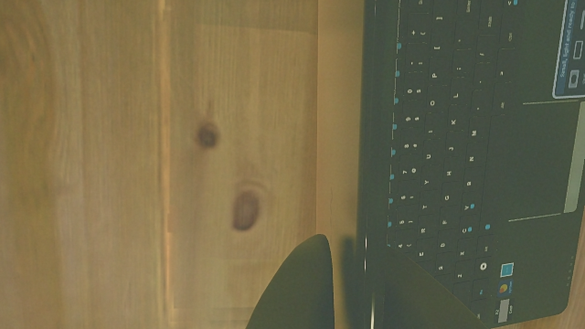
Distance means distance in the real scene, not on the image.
The distance of pixel (x=119, y=243) from pixel (x=134, y=134) is about eight centimetres.
Measured from the camera, pixel (x=270, y=313) is eleven centimetres away.
The depth of pixel (x=178, y=14) is thirty centimetres.
The straight-line distance between pixel (x=270, y=313) and pixel (x=582, y=100) is thirty-two centimetres.
Pixel (x=91, y=261) lies at a distance from pixel (x=40, y=228) of about four centimetres.
From the viewpoint of this photo, pixel (x=134, y=134) is thirty-two centimetres away.
